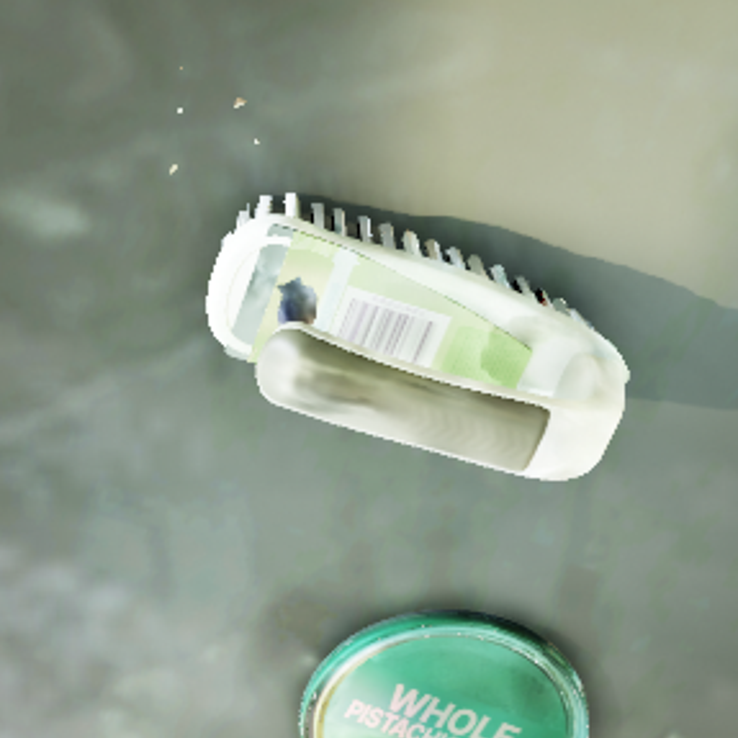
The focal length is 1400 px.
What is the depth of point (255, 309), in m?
0.343
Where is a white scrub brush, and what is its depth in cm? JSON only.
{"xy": [284, 279], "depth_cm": 33.9}
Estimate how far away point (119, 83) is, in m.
0.349
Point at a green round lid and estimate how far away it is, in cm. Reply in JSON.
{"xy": [379, 731], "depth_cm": 43.1}
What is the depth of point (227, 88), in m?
0.349
